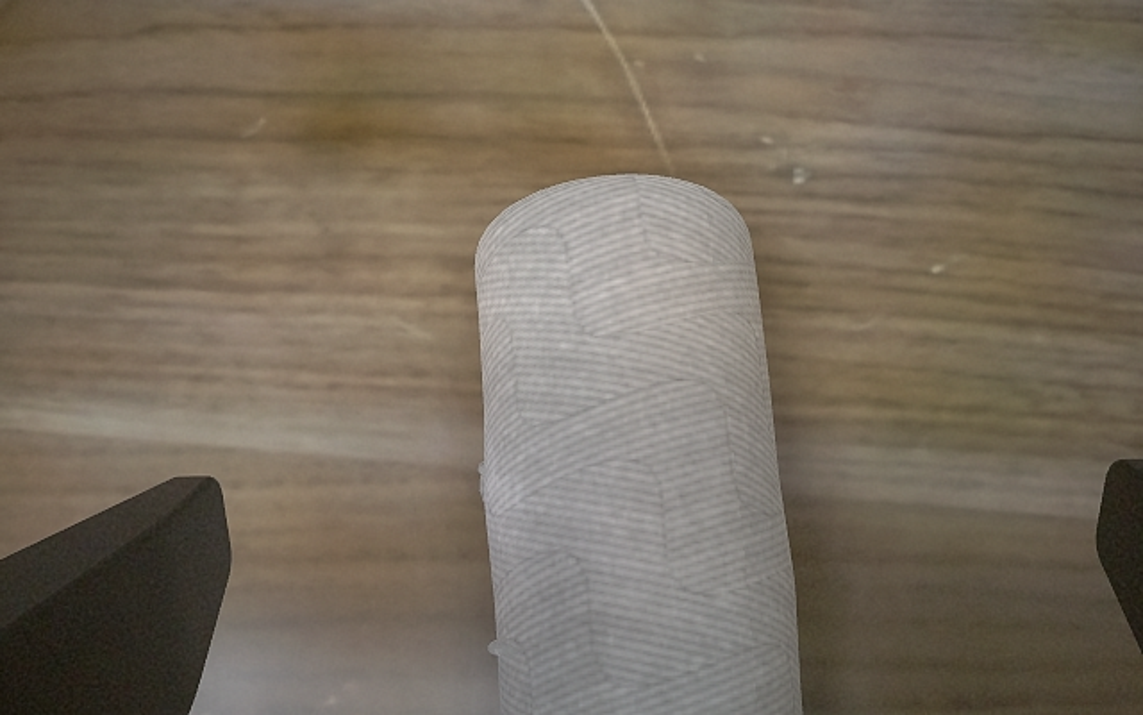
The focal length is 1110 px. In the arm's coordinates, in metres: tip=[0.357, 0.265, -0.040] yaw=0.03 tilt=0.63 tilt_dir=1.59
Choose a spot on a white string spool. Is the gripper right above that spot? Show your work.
White string spool: at (661, 270)
Going straight down, the gripper lands at: (634, 558)
Error right in the image ≈ 0.006 m
Error up in the image ≈ 0.044 m
Image right, in the arm's axes = (cos(yaw), sin(yaw)) = (cos(0.03), sin(0.03)) = (1.000, 0.030)
Image up, in the arm's axes = (-sin(yaw), cos(yaw)) = (-0.030, 1.000)
Move = error right × image right + error up × image up = 0.006 × (1.000, 0.030) + 0.044 × (-0.030, 1.000) = (0.005, 0.044) m
Target = tip + move = (0.357, 0.265) + (0.005, 0.044) = (0.362, 0.309) m
Length of the move = √(0.005² + 0.044²) = 0.044 m
Lined up (within 0.02 m)? 0.044 ≥ 0.02, so no
